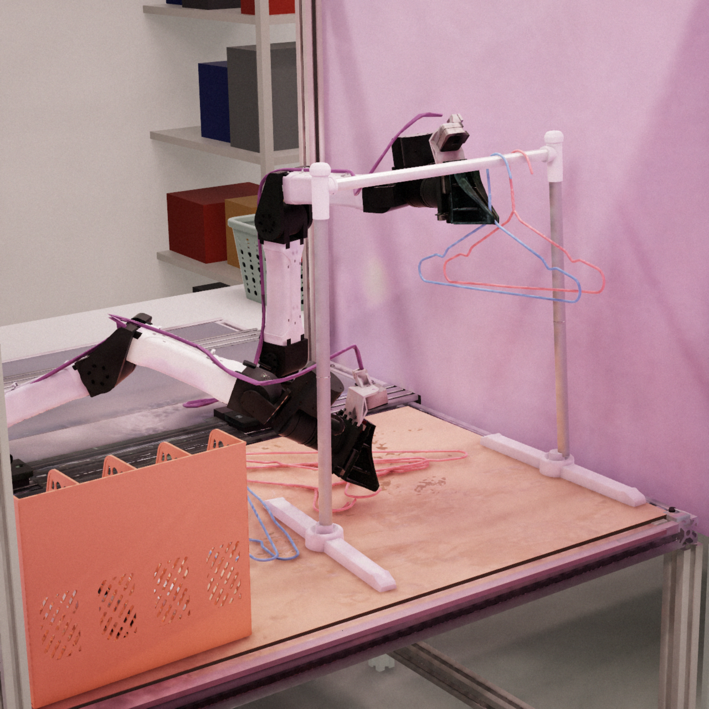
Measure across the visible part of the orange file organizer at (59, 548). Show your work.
True size ~ 28.3 cm
Edge pixels: (109, 455), (161, 665)
Size in pixels = sqrt((161 - 109)**2 + (665 - 455)**2) = 216 px
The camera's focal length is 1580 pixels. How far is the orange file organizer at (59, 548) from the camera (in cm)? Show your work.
Distance = focal length * true size / size in pixels = 1580 * 28.3 / 216 = 207.0 cm
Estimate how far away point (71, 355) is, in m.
3.43
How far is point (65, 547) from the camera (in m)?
1.92
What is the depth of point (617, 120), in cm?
252.5
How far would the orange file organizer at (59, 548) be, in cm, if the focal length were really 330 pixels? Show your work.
Distance = focal length * true size / size in pixels = 330 * 28.3 / 216 = 43.2 cm
